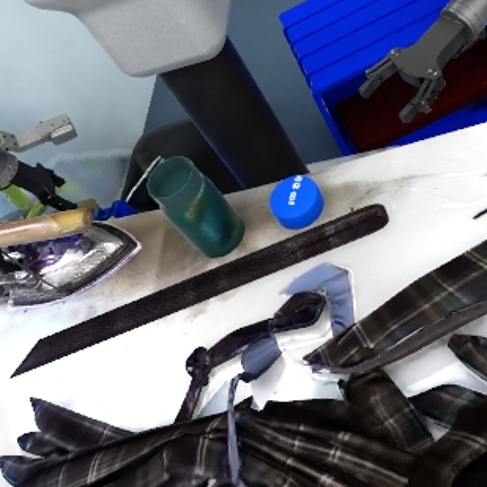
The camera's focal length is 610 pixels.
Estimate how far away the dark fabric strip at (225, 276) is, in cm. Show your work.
Physical size ≈ 55.9 cm
Edge pixels: (23, 358), (386, 212)
Size in the image = √((386 − 23)² + (358 − 212)²) = 391 px
Distance from the camera = focal length × physical size / size in the image = 610 × 55.9 / 391 = 87.2 cm
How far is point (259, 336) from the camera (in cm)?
74.6
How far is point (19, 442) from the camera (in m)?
0.78
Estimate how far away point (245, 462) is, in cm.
60.2
